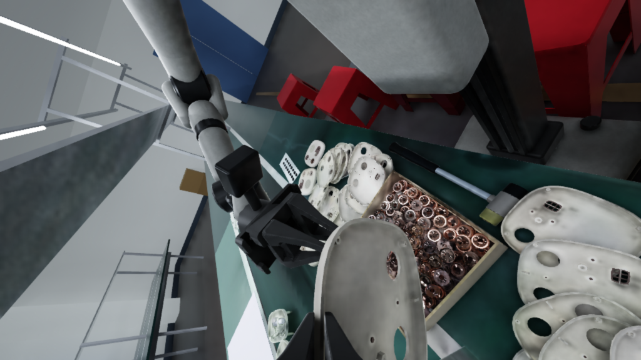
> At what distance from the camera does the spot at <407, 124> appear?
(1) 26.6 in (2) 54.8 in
2
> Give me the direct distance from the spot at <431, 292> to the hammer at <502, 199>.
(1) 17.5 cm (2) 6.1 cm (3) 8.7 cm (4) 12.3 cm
1
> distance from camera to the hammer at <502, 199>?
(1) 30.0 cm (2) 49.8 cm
1
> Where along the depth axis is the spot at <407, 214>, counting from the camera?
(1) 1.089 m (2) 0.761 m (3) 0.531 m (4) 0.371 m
4
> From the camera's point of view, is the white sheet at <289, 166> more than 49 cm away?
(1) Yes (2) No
1
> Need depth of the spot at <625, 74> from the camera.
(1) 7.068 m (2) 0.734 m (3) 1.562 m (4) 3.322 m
2
